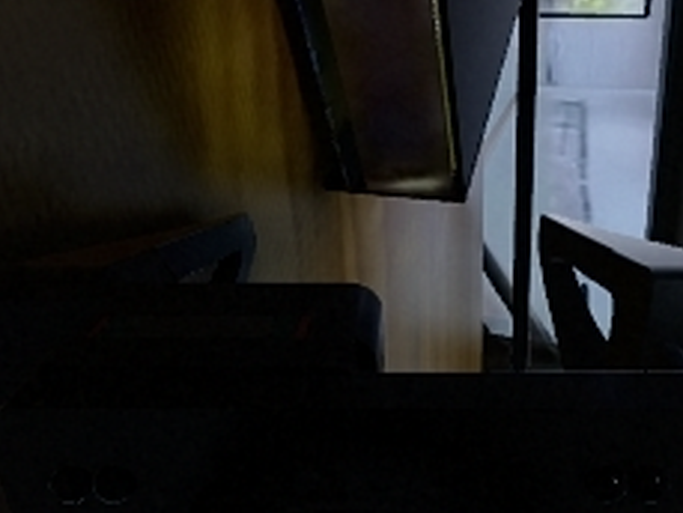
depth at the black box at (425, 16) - 15.9 centimetres
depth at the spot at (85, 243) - 14.3 centimetres
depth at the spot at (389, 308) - 37.2 centimetres
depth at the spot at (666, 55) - 56.5 centimetres
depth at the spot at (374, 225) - 32.5 centimetres
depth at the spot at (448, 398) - 7.9 centimetres
